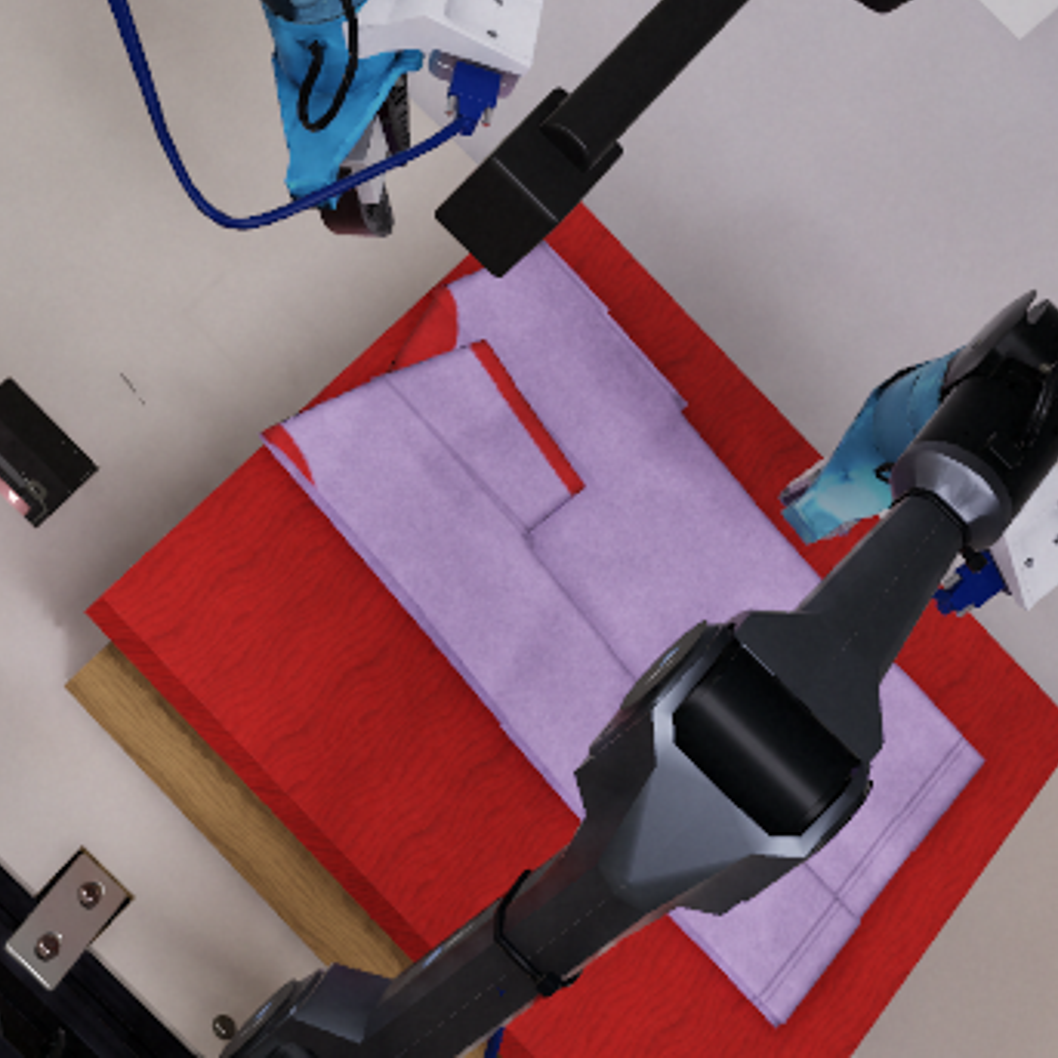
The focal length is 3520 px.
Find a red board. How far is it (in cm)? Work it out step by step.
Location: (254, 578)
Edge pixels: (200, 832), (425, 635)
Size in pixels = sqrt((425 - 200)^2 + (832 - 635)^2) = 299 px
Real size: about 15.5 cm
Depth = focal length * real size / size in pixels = 3520 * 15.5 / 299 = 182.5 cm
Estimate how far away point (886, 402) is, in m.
1.739
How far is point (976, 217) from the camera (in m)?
1.976
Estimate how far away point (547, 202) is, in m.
1.149
